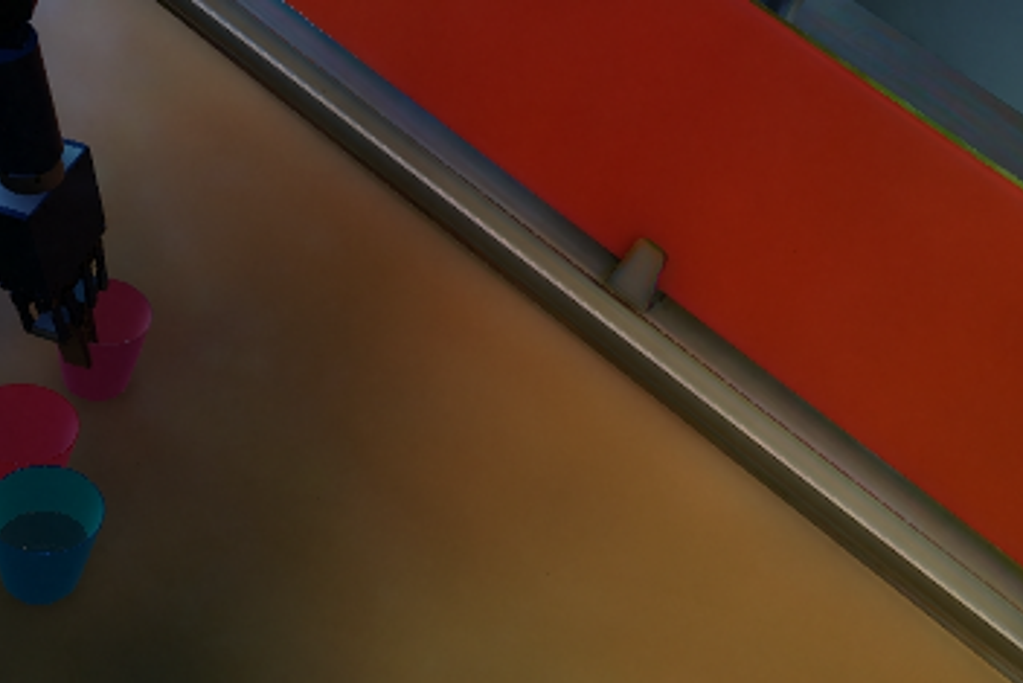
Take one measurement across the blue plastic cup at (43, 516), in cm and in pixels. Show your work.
Physical span ~ 10.0 cm
Endpoints: (43, 465), (43, 603)
Span in pixels = 603 - 465 = 138 px
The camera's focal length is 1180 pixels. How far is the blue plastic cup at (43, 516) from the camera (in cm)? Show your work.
Depth = focal length * physical span / span in pixels = 1180 * 10.0 / 138 = 85.5 cm
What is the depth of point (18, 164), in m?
0.75
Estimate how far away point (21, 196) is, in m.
0.78
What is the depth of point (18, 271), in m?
0.81
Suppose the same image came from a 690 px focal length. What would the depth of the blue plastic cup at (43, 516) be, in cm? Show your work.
Depth = focal length * physical span / span in pixels = 690 * 10.0 / 138 = 50.0 cm
